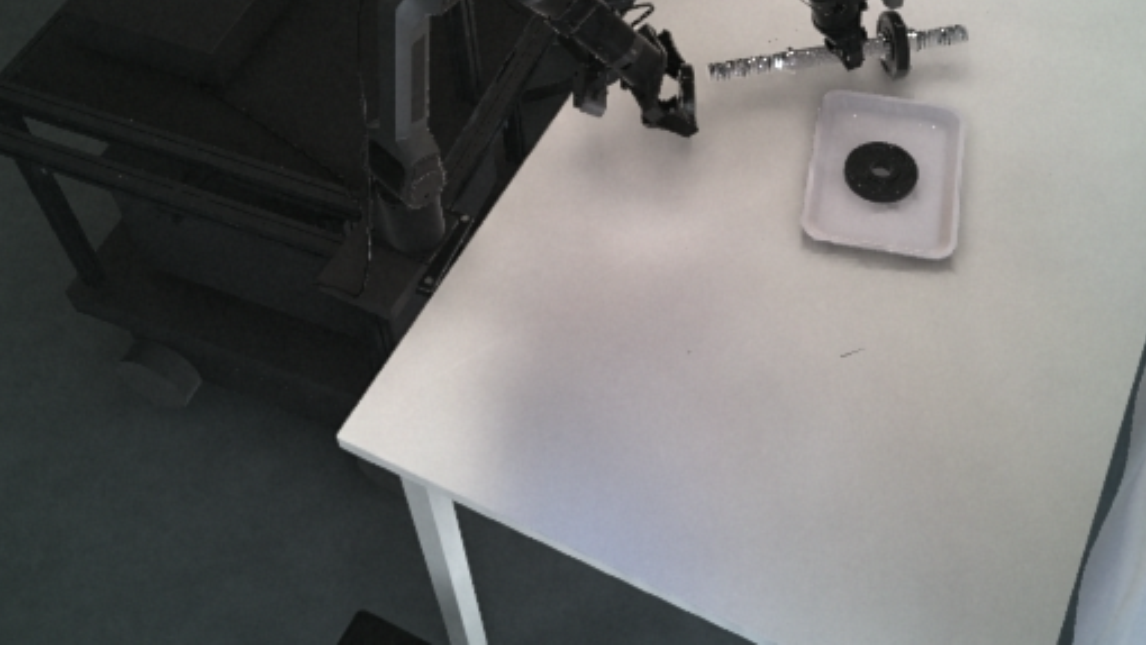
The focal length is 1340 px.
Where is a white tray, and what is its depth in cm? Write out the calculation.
Location: (922, 219)
Endpoints: (809, 163), (961, 185)
Size in pixels = √((961 - 809)² + (185 - 163)²) = 154 px
True size ≈ 19.4 cm
Depth = focal length · true size / size in pixels = 1340 · 19.4 / 154 = 168.8 cm
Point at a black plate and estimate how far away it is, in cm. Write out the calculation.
Location: (899, 183)
Endpoints: (845, 163), (916, 181)
Size in pixels = √((916 - 845)² + (181 - 163)²) = 73 px
True size ≈ 9.3 cm
Depth = focal length · true size / size in pixels = 1340 · 9.3 / 73 = 170.7 cm
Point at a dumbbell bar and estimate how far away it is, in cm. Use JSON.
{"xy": [789, 61], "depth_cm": 181.2}
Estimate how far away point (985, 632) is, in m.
1.37
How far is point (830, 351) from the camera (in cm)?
158.9
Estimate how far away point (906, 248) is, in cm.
166.7
